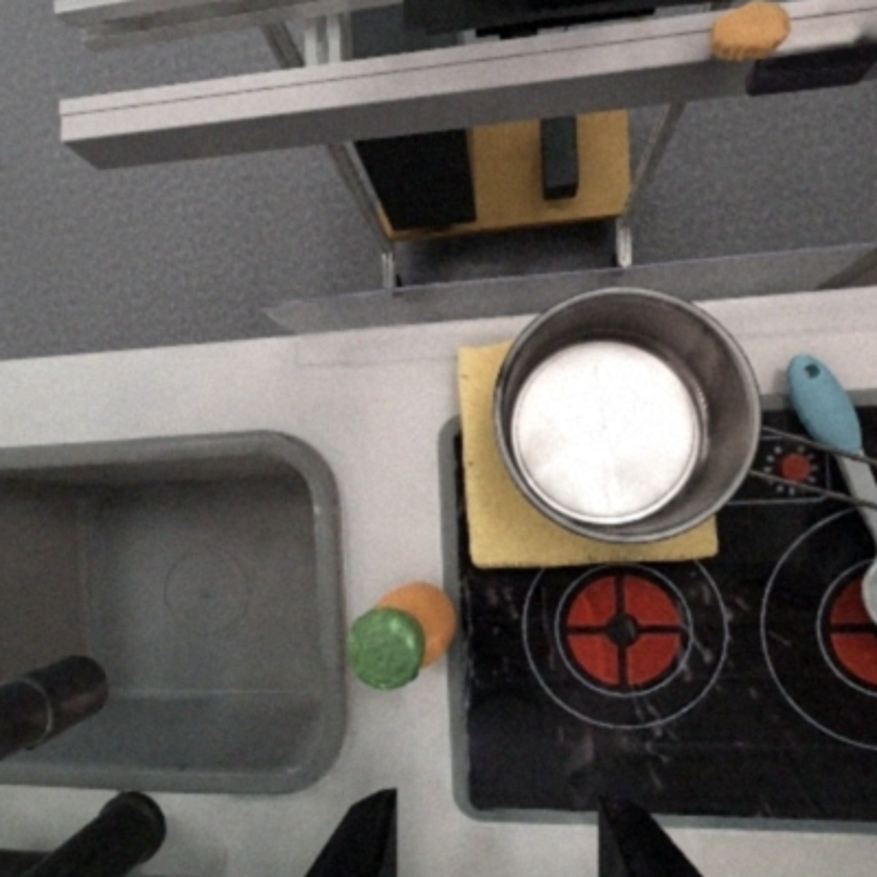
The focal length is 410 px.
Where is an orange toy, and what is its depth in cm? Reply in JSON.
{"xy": [415, 610], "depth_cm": 17.1}
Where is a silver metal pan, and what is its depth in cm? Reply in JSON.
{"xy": [584, 435], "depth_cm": 17.6}
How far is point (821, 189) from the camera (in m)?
0.771
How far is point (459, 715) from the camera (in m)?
0.194
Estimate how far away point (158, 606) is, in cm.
28.2
